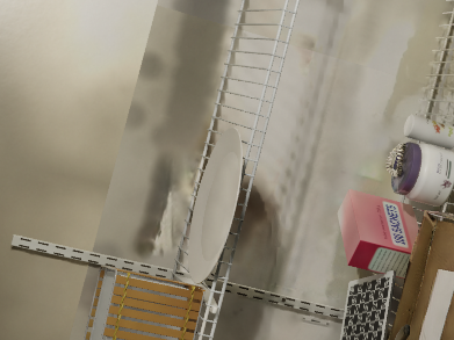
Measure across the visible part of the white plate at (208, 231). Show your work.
Real size: about 27.2 cm
Edges: (196, 282), (234, 127)
Size in the image = sqrt((234 - 196)^2 + (282 - 127)^2) = 160 px
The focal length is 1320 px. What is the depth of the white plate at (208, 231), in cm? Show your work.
Depth = focal length * real size / size in the image = 1320 * 27.2 / 160 = 224.4 cm
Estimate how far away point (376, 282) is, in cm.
243.5
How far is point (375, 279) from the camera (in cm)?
244.3
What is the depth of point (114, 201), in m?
2.461
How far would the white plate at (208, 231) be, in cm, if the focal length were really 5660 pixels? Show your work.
Depth = focal length * real size / size in the image = 5660 * 27.2 / 160 = 962.2 cm
